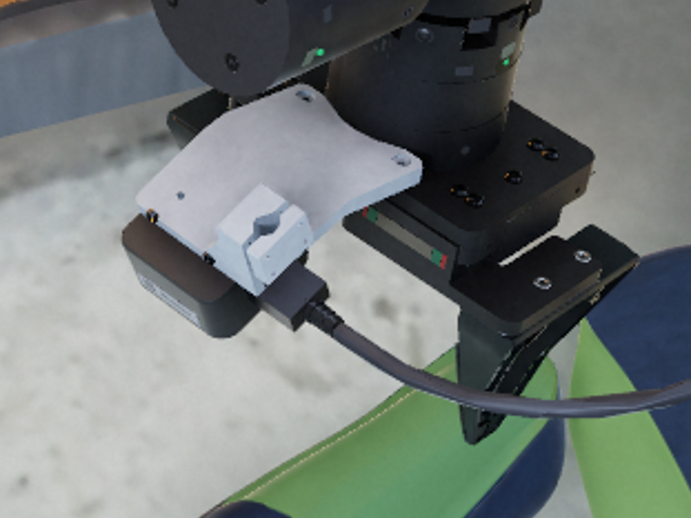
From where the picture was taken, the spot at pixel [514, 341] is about 79.5 centimeters away.
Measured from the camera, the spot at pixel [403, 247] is 80.7 centimeters away.
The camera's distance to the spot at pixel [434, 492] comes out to 95.7 centimeters.
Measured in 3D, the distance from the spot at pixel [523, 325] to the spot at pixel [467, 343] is 2.5 centimeters.
